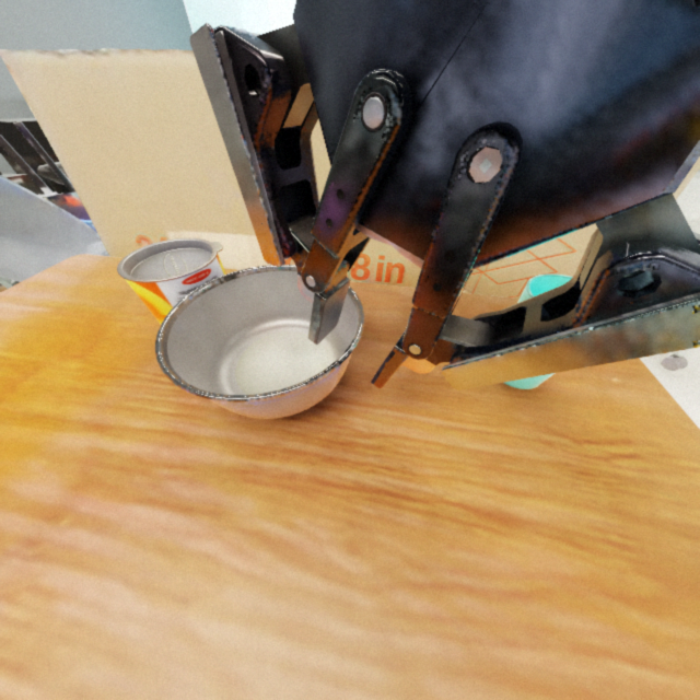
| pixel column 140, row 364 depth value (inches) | 7.0 |
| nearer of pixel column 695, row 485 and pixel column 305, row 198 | pixel column 305, row 198 |
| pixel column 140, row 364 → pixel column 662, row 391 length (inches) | 15.2 |
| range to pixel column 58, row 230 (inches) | 18.8 |
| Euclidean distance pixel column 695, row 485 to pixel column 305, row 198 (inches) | 10.0 |
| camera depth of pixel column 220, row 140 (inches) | 8.8 |
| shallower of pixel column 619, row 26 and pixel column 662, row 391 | pixel column 619, row 26 |
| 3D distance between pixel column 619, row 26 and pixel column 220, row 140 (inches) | 11.7 |
